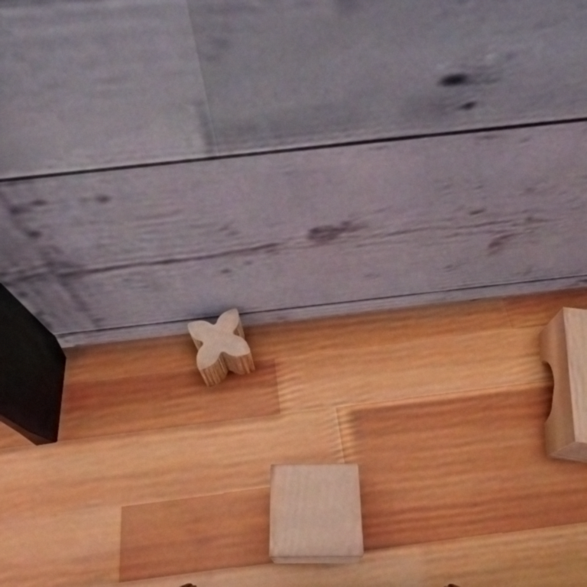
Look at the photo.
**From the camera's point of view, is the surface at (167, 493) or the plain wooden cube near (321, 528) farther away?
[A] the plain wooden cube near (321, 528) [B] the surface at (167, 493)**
B

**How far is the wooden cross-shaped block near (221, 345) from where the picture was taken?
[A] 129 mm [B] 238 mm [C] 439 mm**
B

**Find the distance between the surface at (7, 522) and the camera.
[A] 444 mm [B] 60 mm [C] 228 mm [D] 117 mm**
C

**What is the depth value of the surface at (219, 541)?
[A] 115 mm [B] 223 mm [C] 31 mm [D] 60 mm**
B

